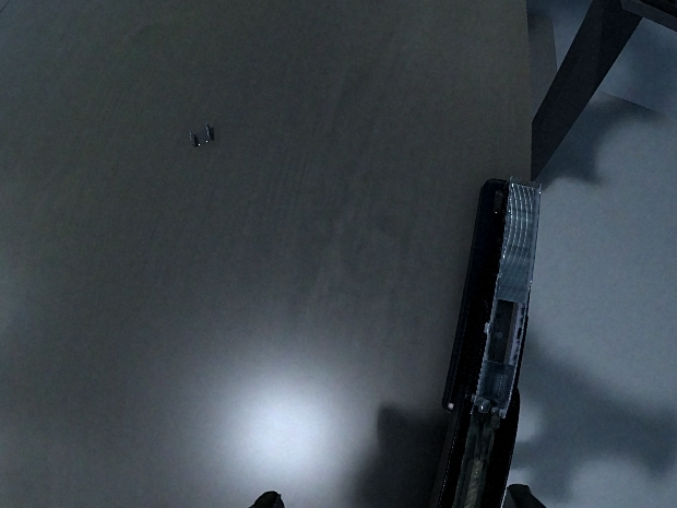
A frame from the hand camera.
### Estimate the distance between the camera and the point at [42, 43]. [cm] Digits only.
31.5

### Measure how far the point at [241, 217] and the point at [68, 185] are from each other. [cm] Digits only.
14.8

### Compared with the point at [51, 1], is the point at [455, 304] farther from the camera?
No.

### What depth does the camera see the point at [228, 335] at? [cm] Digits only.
19.6

